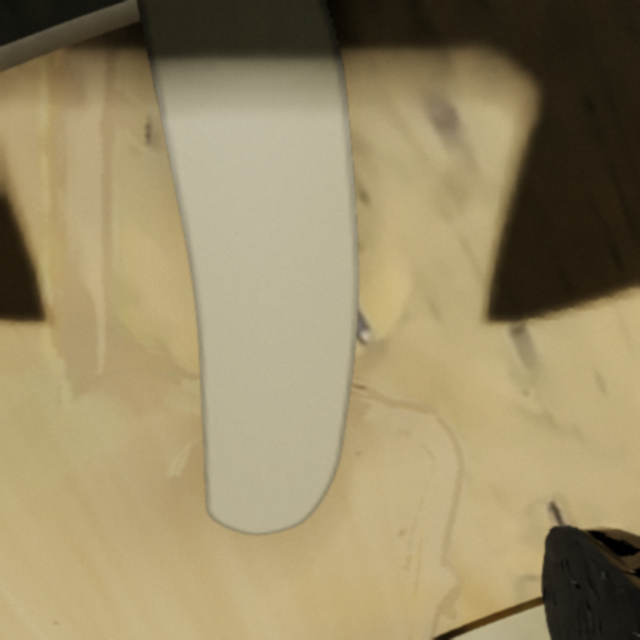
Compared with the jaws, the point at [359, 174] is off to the right.
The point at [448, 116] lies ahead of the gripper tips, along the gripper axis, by 2.4 cm.
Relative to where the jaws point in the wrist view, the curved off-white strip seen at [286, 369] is 0.5 cm up.
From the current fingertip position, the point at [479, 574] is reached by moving 3.6 cm right, 4.1 cm down and 4.6 cm forward.
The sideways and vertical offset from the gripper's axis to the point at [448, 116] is 2.2 cm right and 4.1 cm up.
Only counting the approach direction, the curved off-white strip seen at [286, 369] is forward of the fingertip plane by 3.2 cm.
